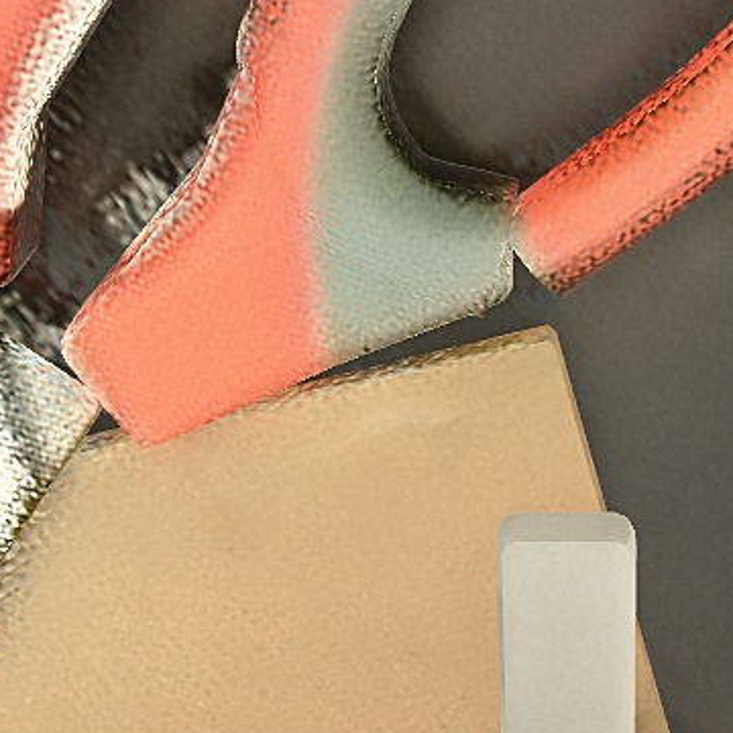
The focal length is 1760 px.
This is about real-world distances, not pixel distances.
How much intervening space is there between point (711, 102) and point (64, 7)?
50 mm

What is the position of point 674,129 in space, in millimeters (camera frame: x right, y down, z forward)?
(24, -18, 135)

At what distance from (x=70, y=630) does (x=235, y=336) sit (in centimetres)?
3.7

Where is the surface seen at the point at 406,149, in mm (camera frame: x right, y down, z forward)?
(3, -17, 140)

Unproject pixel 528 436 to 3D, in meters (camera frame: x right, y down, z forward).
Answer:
(0.014, 0.006, 0.153)

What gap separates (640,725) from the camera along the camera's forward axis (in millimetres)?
164

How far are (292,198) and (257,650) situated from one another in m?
0.05

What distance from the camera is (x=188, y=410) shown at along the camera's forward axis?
0.15 m

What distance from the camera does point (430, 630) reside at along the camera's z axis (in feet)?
0.53

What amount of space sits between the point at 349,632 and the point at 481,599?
0.041 ft

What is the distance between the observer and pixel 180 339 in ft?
0.48

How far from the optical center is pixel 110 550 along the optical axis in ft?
0.53

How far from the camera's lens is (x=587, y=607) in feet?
0.30

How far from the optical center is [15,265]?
5.74 inches

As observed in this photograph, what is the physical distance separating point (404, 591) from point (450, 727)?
0.050 feet

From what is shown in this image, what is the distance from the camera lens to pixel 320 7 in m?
0.13

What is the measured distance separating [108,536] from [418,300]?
0.127 feet

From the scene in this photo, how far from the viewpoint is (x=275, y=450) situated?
156 mm
